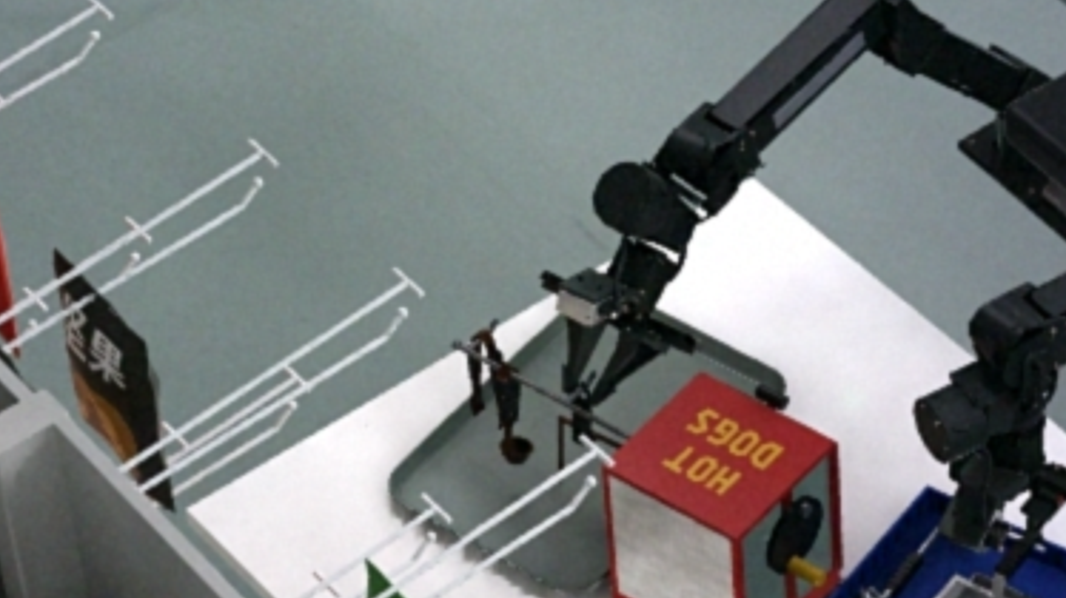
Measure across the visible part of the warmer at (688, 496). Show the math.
Physical size: about 22.3 cm
Edges: (607, 533), (823, 435)
Apparent size = sqrt((823 - 607)^2 + (533 - 435)^2) = 237 px
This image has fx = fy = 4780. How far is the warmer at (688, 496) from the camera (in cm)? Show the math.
Depth = focal length * physical size / apparent size = 4780 * 22.3 / 237 = 449.8 cm
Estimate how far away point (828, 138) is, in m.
6.040
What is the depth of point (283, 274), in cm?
595.2
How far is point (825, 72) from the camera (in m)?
4.517
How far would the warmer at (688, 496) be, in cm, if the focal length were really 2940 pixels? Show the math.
Depth = focal length * physical size / apparent size = 2940 * 22.3 / 237 = 276.6 cm
